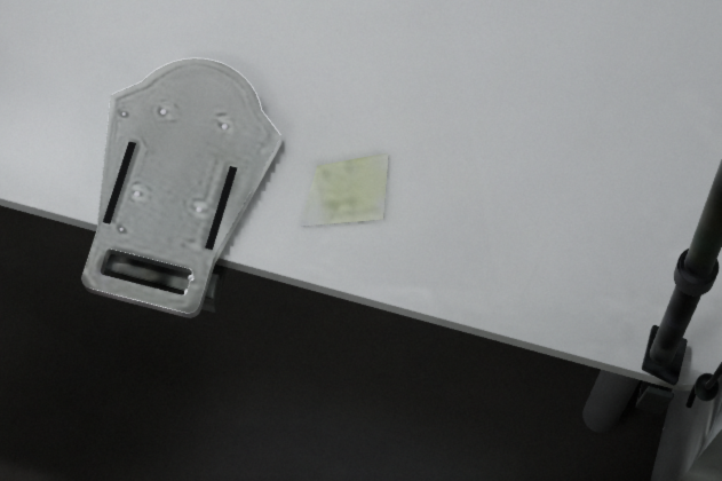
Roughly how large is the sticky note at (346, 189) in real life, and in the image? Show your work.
Actual span ≈ 8.2 cm
Edges: (309, 192), (385, 186)
Apparent span = √((385 − 309)² + (192 − 186)²) = 76 px
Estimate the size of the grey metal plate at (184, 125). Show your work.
Actual span ≈ 28.6 cm
Edges: (147, 307), (211, 59)
Apparent span = √((211 − 147)² + (307 − 59)²) = 256 px
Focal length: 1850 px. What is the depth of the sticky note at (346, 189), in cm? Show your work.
Depth = focal length × actual span / apparent span = 1850 × 8.2 / 76 = 199.6 cm
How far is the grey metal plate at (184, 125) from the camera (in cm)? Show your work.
Depth = focal length × actual span / apparent span = 1850 × 28.6 / 256 = 206.7 cm
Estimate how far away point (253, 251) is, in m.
1.972
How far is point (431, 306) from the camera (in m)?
1.940
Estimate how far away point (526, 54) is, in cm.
203.4
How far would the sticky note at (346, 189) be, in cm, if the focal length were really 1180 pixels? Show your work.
Depth = focal length × actual span / apparent span = 1180 × 8.2 / 76 = 127.3 cm
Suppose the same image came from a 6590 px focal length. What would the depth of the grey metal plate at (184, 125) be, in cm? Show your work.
Depth = focal length × actual span / apparent span = 6590 × 28.6 / 256 = 736.2 cm
